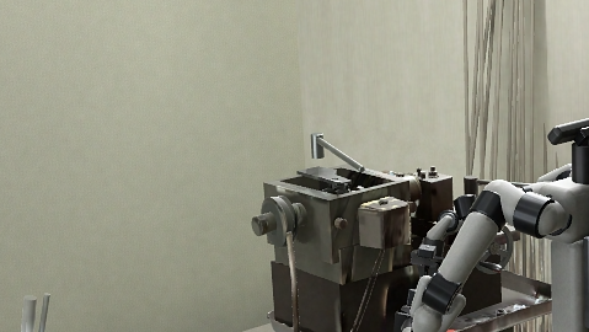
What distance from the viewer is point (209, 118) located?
5.37 m

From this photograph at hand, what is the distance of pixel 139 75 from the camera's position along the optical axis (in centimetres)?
516.5

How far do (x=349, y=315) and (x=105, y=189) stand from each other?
1765mm

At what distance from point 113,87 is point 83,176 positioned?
0.34 meters

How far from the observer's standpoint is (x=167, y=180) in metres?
5.31

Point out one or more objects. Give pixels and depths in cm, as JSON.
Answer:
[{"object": "long grey metal lever", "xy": [317, 143], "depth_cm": 373.0}]

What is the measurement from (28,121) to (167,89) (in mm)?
570

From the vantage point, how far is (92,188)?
16.808 feet

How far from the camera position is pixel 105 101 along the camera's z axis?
5.10 meters

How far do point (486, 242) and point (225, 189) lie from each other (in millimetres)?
2394

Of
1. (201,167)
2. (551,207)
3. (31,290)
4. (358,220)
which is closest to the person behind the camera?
(551,207)

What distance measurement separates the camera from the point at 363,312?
3.66m

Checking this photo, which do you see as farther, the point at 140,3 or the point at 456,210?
the point at 140,3

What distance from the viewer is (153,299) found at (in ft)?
17.55

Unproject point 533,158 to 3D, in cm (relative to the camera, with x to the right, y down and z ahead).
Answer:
(76.5, -2.6, 448.1)

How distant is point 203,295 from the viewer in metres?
5.49

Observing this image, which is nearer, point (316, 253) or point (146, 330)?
point (316, 253)

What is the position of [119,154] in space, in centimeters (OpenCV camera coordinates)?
(-64.2, -4.3, 516.7)
